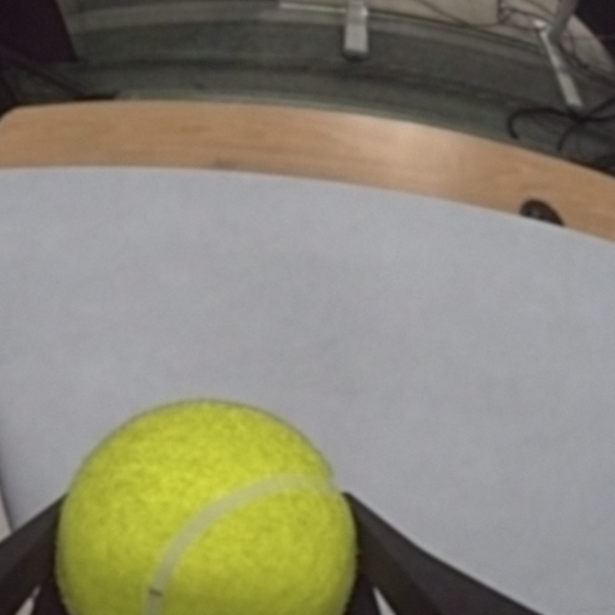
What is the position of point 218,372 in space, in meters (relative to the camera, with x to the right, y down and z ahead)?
(-0.058, 0.042, 0.302)

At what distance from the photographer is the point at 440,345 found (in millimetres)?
321

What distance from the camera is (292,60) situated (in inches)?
51.34

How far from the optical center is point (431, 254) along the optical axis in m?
0.347

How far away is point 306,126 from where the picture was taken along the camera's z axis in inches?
16.23

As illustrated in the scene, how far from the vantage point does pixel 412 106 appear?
1.260 m

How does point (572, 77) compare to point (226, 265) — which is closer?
point (226, 265)

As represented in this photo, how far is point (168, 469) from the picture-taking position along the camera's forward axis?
0.239ft

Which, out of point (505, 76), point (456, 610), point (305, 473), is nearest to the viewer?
point (456, 610)

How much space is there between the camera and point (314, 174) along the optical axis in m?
0.391

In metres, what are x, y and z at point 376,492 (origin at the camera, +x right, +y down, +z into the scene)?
(0.047, 0.115, 0.281)

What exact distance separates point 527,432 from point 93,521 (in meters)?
0.308

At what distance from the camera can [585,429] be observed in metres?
0.307

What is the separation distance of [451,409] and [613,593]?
0.672ft

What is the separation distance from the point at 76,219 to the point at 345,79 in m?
1.156

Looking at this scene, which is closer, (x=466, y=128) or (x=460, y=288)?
(x=460, y=288)

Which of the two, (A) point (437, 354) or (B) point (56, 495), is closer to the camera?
(B) point (56, 495)

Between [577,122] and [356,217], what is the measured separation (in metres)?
1.396

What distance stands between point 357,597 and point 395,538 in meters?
0.023

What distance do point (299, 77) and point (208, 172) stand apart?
107.2 centimetres

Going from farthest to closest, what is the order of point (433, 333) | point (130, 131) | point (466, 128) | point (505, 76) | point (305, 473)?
point (505, 76), point (466, 128), point (130, 131), point (433, 333), point (305, 473)

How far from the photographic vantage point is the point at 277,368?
30.6 cm

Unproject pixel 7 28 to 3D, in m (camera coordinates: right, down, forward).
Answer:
(-0.749, -0.786, 0.932)
